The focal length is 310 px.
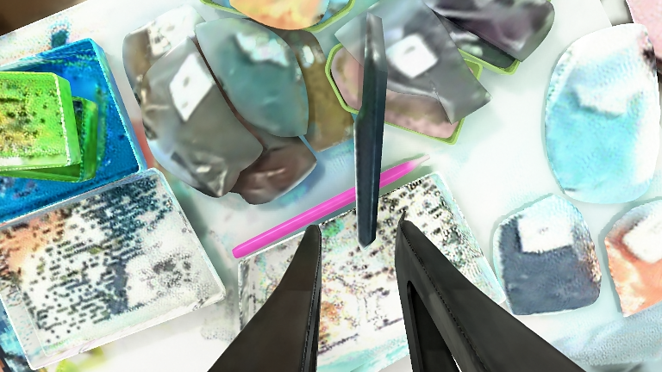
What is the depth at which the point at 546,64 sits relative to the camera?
0.549ft

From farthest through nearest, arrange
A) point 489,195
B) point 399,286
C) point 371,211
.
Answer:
point 489,195 > point 371,211 > point 399,286

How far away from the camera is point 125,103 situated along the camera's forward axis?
17.2 cm

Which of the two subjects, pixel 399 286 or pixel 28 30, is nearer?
pixel 399 286

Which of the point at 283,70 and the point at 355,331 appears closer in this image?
the point at 283,70

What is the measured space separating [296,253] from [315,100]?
10.4 cm

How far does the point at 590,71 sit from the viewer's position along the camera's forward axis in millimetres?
162

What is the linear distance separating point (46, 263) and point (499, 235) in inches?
10.22

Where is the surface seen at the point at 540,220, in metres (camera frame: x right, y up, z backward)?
(0.115, -0.019, -0.169)

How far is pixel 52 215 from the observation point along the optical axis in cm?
17.5

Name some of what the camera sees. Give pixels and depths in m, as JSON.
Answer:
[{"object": "grey-brown packet", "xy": [209, 165], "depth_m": 0.164}, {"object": "black tweezers", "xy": [368, 190], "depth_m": 0.154}, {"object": "muted teal packet", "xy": [261, 80], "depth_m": 0.159}, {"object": "turquoise packet", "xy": [623, 129], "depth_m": 0.165}]

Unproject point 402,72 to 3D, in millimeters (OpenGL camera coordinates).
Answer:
(36, 57, -155)

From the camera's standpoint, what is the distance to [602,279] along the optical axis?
178 millimetres

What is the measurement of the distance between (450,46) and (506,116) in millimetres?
52

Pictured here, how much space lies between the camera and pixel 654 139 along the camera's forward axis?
0.544 feet

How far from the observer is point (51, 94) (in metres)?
0.155

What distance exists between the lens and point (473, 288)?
2.62 inches

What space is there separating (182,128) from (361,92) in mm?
96
